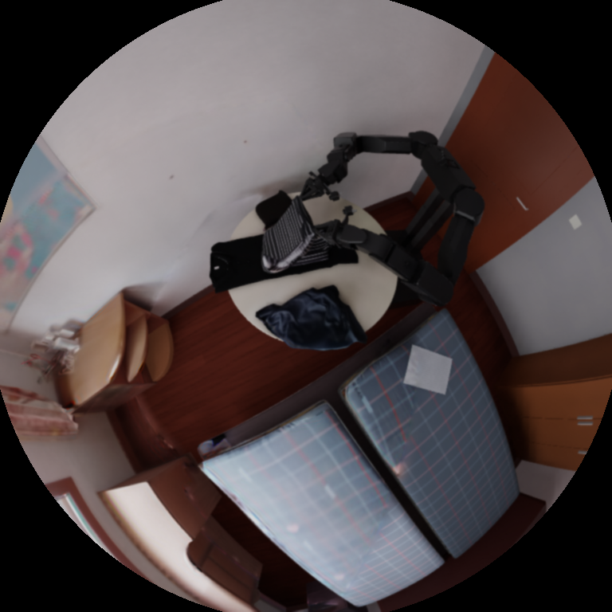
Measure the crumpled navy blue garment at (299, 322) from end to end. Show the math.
Physical span ~ 35.0 cm
Edges: (267, 329), (353, 313)
Apparent span = sqrt((353 - 267)**2 + (329 - 313)**2) = 87 px
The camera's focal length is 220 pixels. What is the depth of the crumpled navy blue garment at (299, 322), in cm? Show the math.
Depth = focal length * physical span / apparent span = 220 * 35.0 / 87 = 88.5 cm
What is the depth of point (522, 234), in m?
1.072
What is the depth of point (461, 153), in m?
1.173
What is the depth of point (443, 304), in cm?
63.8
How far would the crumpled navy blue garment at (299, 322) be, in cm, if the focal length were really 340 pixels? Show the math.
Depth = focal length * physical span / apparent span = 340 * 35.0 / 87 = 136.8 cm
